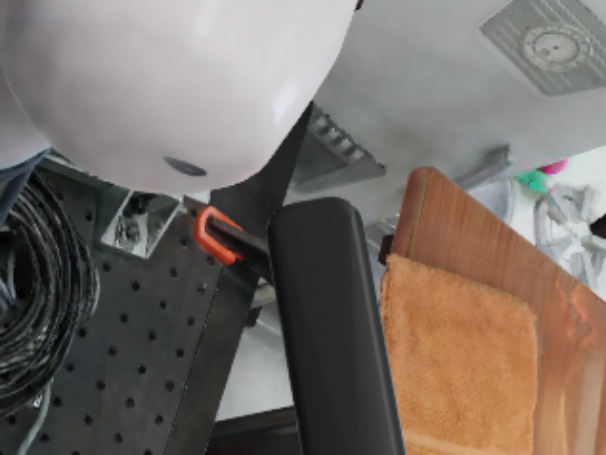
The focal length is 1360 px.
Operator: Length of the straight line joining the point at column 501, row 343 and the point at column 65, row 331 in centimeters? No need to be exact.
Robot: approximately 40 cm
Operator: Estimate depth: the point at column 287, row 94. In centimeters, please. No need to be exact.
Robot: approximately 42 cm
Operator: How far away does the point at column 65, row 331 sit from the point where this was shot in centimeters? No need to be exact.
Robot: approximately 82 cm
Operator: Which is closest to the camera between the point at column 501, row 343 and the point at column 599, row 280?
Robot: the point at column 501, row 343
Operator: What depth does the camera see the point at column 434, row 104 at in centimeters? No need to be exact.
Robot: approximately 130 cm
